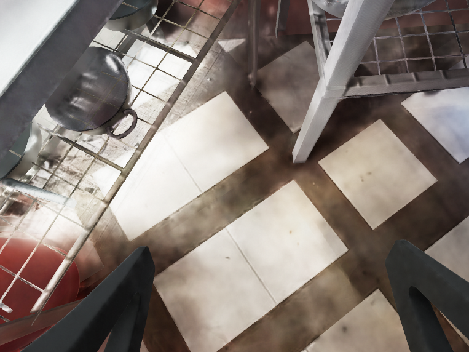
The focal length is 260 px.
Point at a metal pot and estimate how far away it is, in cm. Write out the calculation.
Pixel: (74, 98)
Endpoints: (77, 131), (126, 67)
Size in the image = √((126 - 77)² + (131 - 67)²) = 81 px
True size ≈ 15.4 cm
Depth = focal length · true size / size in the image = 260 · 15.4 / 81 = 49.4 cm
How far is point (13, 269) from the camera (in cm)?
62.9
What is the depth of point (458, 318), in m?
0.067
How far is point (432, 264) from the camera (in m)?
0.078
